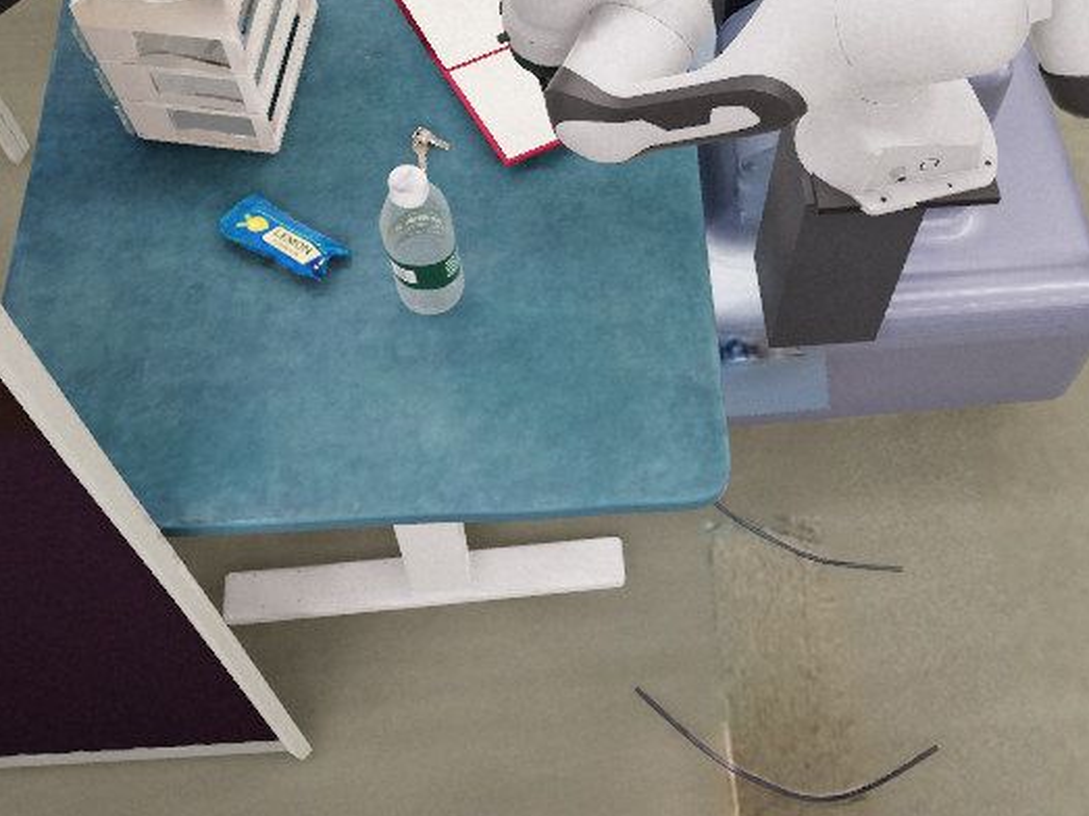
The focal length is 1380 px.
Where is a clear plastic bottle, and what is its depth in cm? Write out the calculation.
Pixel: (417, 265)
Endpoints: (389, 258), (455, 241)
Size in pixels = sqrt((455 - 389)^2 + (258 - 241)^2) = 68 px
Physical size: about 6.2 cm
Distance from the camera = focal length * physical size / size in pixels = 1380 * 6.2 / 68 = 125.8 cm
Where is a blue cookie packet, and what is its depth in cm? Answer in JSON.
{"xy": [294, 255], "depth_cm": 137.4}
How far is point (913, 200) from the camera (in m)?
1.486
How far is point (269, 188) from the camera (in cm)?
144.7
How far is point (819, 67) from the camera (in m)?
0.986
